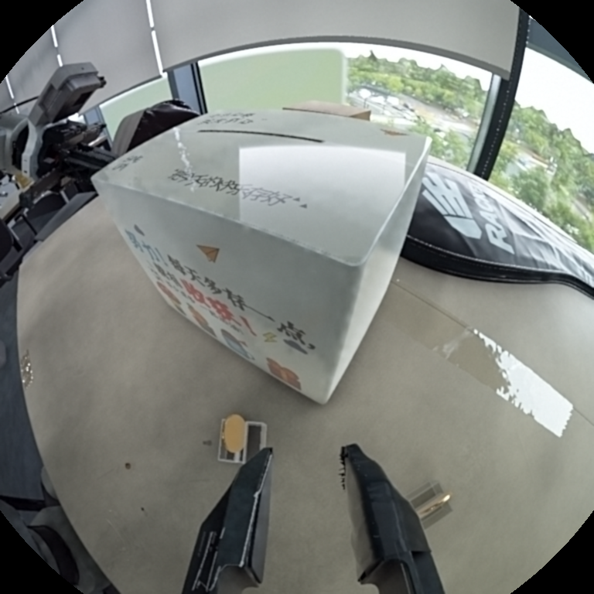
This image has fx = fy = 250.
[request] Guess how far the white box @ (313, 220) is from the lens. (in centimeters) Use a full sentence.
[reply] Along the camera's viewing axis, the white box @ (313, 220) is 6.2 cm out.
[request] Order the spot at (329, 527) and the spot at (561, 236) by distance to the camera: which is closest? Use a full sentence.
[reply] Comparing the spot at (329, 527) and the spot at (561, 236), the smaller distance from the camera belongs to the spot at (329, 527).
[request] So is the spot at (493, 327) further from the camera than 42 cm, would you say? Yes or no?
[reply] no
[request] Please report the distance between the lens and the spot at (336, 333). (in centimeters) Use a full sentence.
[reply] From the lens, the spot at (336, 333) is about 7.7 cm away.
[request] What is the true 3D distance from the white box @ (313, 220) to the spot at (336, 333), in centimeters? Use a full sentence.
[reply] The vector from the white box @ (313, 220) to the spot at (336, 333) has a length of 3.5 cm.
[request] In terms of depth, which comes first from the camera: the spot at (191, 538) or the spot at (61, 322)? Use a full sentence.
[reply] Of the spot at (191, 538) and the spot at (61, 322), the one in front from the camera's view is the spot at (191, 538).
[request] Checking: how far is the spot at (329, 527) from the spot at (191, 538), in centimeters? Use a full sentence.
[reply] The direct distance between the spot at (329, 527) and the spot at (191, 538) works out to 9.7 cm.
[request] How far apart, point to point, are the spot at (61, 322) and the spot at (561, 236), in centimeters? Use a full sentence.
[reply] distance from the spot at (61, 322) to the spot at (561, 236) is roughly 77.7 cm
